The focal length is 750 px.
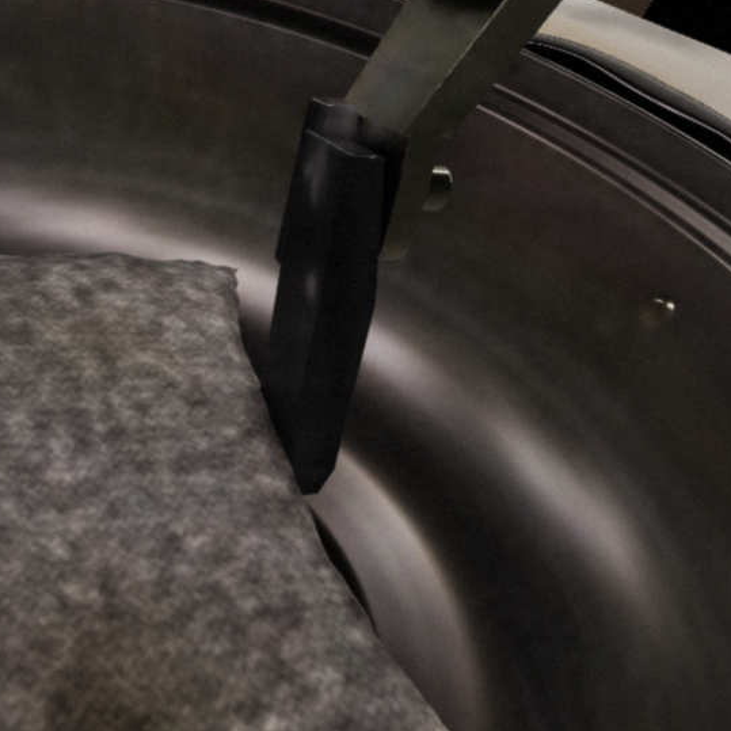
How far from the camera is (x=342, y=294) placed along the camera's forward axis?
11.4cm

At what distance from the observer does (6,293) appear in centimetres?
12.8

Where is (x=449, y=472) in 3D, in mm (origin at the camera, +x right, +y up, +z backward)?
(19, -29, -194)

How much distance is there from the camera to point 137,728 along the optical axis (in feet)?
0.267

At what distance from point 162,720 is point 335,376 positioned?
5.8cm

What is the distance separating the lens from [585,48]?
219mm

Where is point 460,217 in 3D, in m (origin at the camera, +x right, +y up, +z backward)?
(0.020, 0.033, -0.201)

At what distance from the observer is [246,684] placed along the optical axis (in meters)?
0.090

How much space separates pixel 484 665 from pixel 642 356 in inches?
2.94

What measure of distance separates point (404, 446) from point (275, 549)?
0.095m

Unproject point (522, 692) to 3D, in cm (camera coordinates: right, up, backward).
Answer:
(3.2, -6.9, -15.8)

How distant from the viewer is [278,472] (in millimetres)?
119

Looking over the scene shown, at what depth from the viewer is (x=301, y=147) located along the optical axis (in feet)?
0.383

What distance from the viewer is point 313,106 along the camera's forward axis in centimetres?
11.7

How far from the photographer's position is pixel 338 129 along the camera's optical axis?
116 mm

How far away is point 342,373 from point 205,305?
0.129 ft
